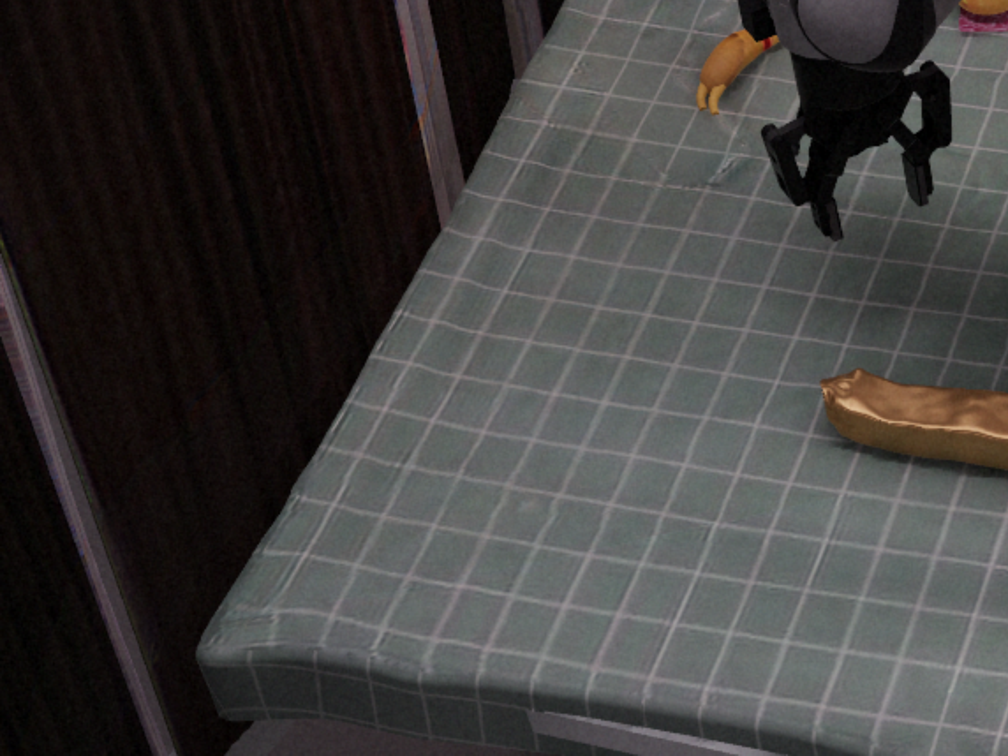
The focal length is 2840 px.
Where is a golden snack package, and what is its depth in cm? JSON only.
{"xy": [963, 415], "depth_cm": 193.9}
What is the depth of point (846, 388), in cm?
197.1
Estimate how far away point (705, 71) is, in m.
2.287
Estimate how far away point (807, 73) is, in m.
1.942
